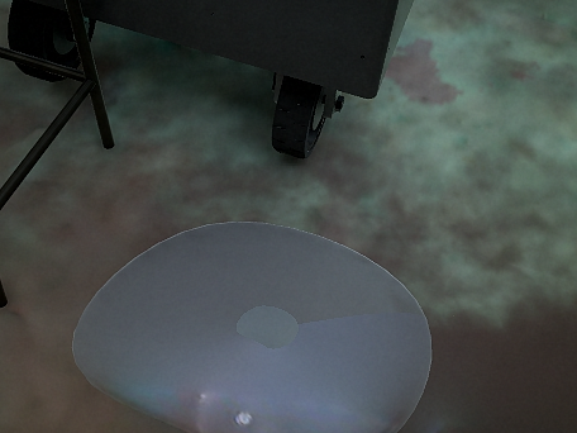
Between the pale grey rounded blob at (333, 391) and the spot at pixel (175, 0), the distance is 44.8 cm.
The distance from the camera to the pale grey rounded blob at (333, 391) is 74.4 cm.
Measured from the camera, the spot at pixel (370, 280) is 83.8 cm away.
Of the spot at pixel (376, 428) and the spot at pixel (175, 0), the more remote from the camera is the spot at pixel (175, 0).
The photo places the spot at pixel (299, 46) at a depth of 85.1 cm.
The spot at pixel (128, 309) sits 78.7 cm from the camera.
